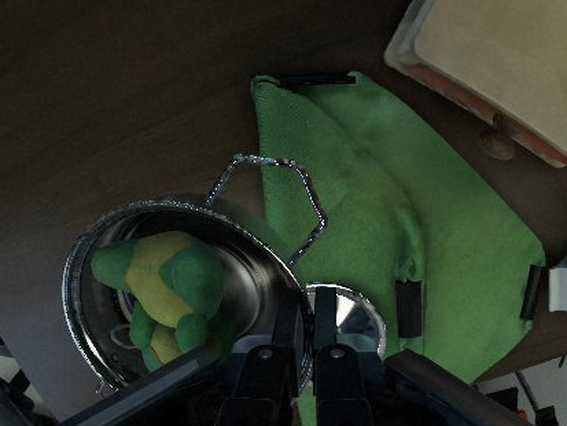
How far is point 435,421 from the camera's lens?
0.099 m

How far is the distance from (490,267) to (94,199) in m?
0.304

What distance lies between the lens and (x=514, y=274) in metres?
0.287

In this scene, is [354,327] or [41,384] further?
[41,384]

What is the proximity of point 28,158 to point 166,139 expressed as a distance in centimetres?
12.6

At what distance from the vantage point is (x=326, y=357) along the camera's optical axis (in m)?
0.107

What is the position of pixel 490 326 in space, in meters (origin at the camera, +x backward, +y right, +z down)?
(-0.303, 0.166, 0.088)

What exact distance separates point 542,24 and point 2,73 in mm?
362

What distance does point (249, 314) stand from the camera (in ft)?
0.562

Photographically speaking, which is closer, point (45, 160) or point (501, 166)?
point (501, 166)

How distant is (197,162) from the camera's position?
0.290m

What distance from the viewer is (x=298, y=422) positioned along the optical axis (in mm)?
354

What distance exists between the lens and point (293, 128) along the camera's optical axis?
10.59 inches

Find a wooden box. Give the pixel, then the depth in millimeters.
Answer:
(461, 39), 148 millimeters

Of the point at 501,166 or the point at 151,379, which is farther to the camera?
the point at 501,166

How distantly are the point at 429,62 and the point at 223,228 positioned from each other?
0.337 feet

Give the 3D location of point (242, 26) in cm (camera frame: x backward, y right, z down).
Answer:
(-26.0, -2.9, -12.1)

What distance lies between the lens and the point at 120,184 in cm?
30.1
